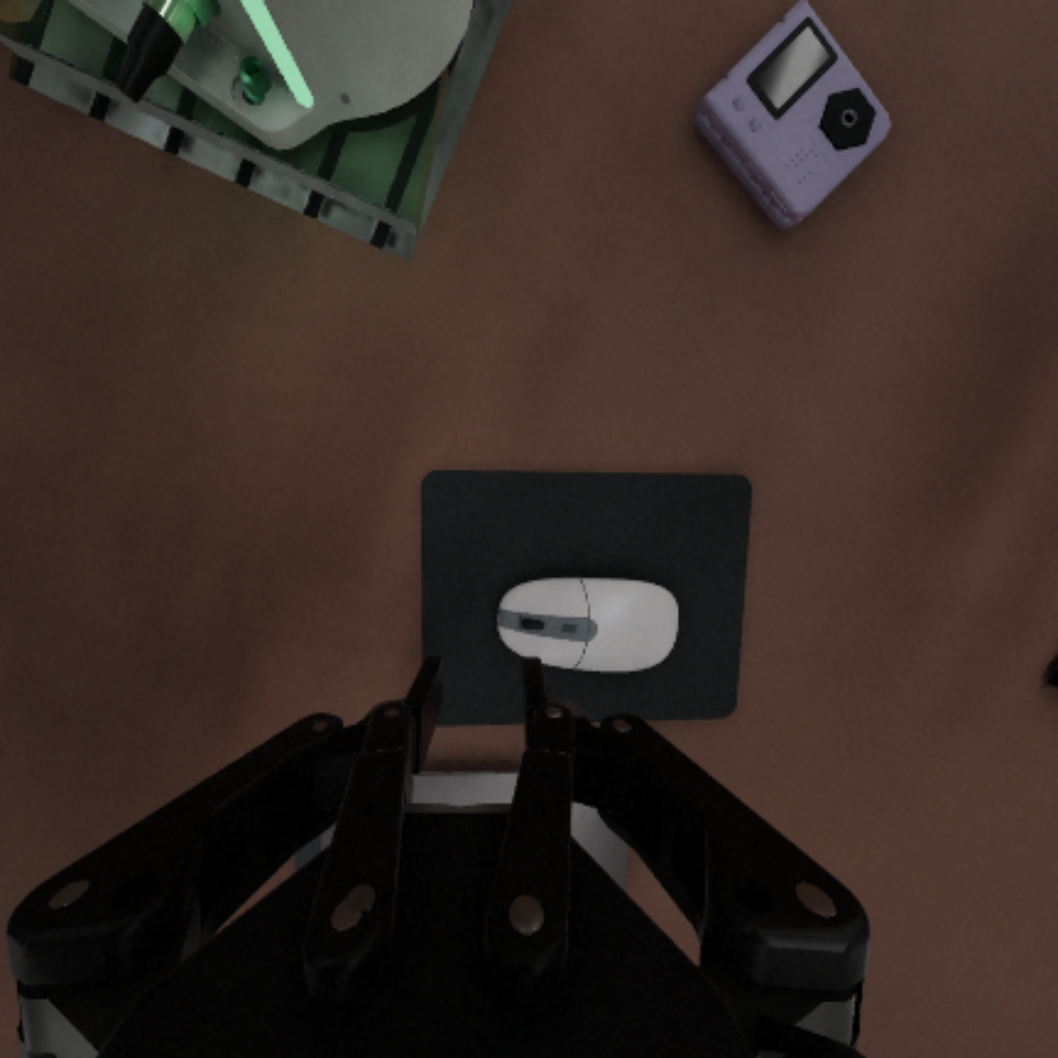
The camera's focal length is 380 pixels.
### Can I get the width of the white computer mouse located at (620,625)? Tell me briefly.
About 0.056 m across.

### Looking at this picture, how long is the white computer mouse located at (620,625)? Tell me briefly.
Around 0.111 m long.

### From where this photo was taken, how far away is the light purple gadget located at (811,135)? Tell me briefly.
Maybe 0.210 m.

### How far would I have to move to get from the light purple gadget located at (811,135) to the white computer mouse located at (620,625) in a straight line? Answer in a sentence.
My estimate is 0.295 m.

